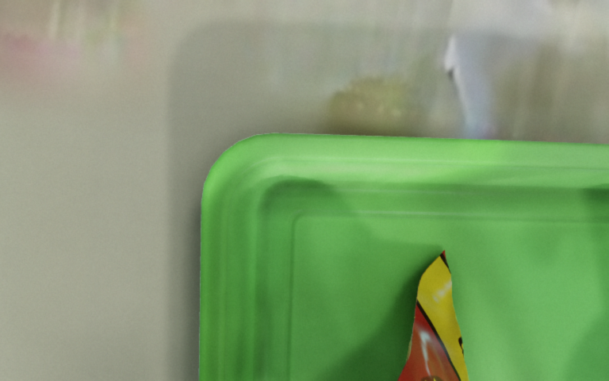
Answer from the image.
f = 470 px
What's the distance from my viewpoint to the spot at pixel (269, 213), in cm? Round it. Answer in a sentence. Along the camera's viewing axis, the spot at pixel (269, 213) is 22 cm out.
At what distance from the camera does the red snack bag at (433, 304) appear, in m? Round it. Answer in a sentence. From the lens, the red snack bag at (433, 304) is about 0.21 m away.
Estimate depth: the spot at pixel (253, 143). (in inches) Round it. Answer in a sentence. In camera coordinates, the spot at pixel (253, 143) has a depth of 7 in.
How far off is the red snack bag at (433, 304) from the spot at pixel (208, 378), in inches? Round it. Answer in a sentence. A straight line from the spot at pixel (208, 378) to the red snack bag at (433, 304) would be 4 in long.
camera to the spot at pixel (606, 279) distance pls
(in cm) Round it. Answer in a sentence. The distance between the lens and the spot at pixel (606, 279) is 24 cm.
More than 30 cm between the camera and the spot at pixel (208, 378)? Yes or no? No.
